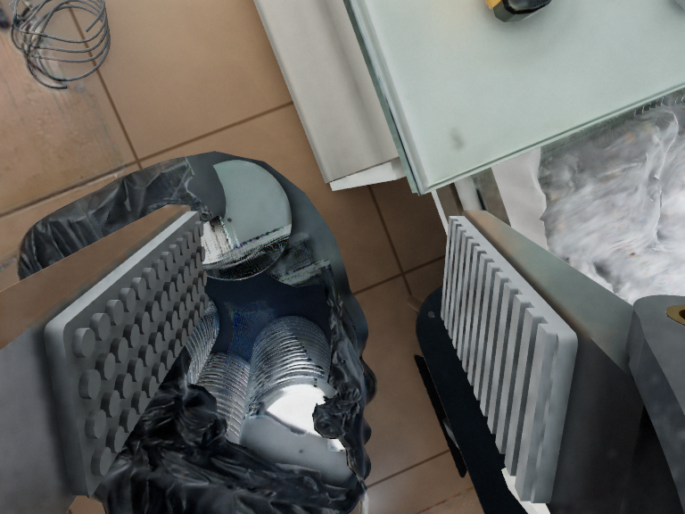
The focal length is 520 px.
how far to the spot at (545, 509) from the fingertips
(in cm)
about 41.3 cm

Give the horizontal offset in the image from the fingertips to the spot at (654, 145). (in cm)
18.3 cm right

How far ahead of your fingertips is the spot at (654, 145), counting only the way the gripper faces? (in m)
about 0.204 m

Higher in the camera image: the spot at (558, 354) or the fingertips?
the fingertips

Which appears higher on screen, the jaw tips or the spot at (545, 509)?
the jaw tips

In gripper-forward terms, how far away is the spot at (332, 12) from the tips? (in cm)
about 37.6 cm

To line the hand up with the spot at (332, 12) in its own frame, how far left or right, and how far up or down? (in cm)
0.5 cm left and 9.4 cm up

